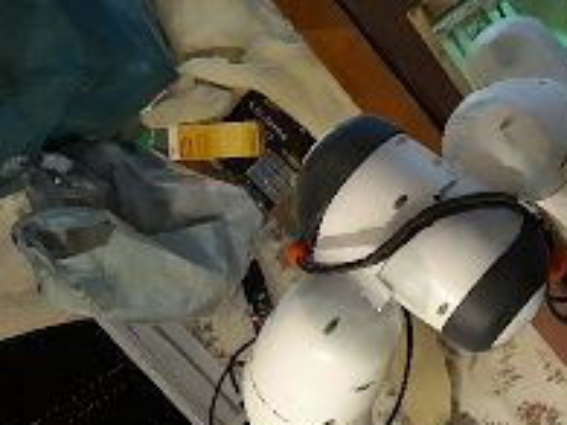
How far off is the plastic bag near (135, 231) from the yellow orange box near (225, 147)?
[A] 0.12 meters
[B] 0.17 meters
[C] 0.08 meters
Answer: [B] 0.17 meters
Measure how far the surface at (501, 379) and the teal bag near (97, 48) are from each other.
[A] 0.14 meters
[B] 0.07 meters
[C] 0.70 meters
[D] 0.32 meters
Answer: [C] 0.70 meters
whats closer to the camera the surface at (504, 59) or the plastic bag near (135, 231)
[A] the plastic bag near (135, 231)
[B] the surface at (504, 59)
Answer: [B] the surface at (504, 59)
